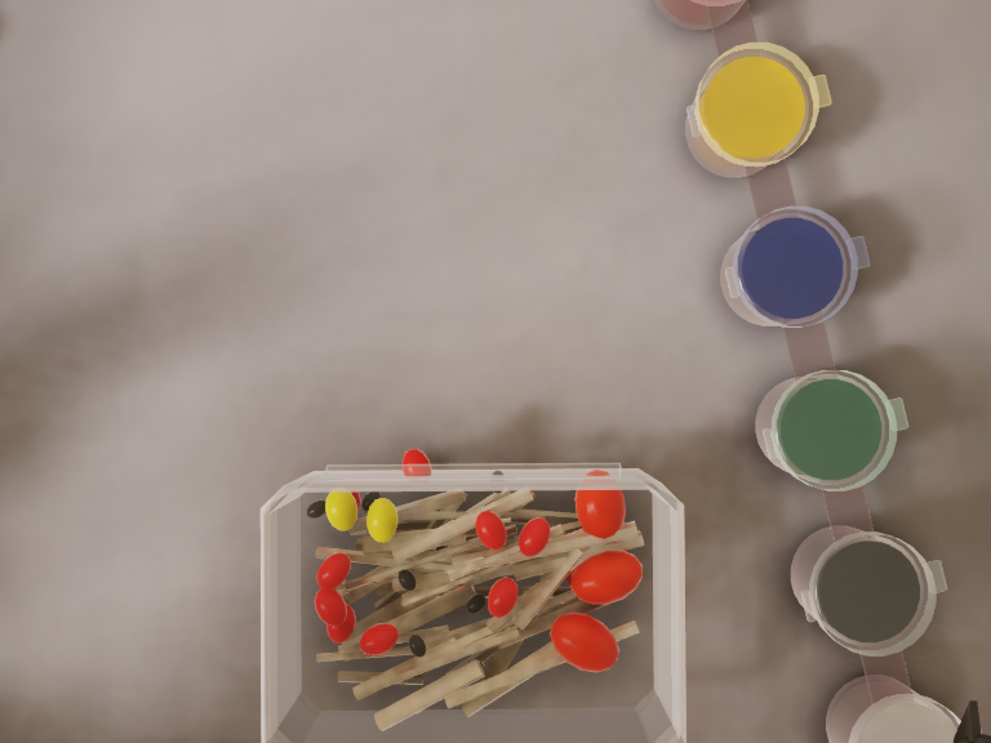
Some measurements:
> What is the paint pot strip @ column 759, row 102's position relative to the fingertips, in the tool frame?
47mm right, 46mm up, 111mm forward.
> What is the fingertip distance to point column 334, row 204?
Around 129mm.
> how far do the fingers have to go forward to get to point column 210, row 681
Around 73mm.
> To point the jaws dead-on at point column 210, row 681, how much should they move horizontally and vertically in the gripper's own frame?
62mm left, 65mm down.
